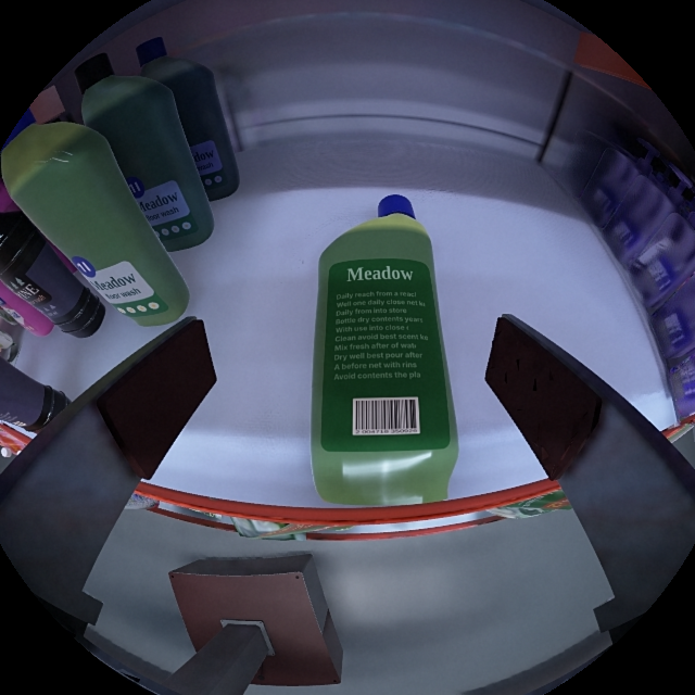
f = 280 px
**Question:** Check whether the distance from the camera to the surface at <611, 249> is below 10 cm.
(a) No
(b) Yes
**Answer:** (a) No

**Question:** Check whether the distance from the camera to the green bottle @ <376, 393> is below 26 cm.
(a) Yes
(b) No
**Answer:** (a) Yes

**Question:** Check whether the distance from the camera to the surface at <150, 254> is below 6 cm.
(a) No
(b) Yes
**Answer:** (a) No

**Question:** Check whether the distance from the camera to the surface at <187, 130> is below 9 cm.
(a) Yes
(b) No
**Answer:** (b) No

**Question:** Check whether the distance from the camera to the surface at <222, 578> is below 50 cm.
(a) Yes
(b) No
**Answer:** (b) No

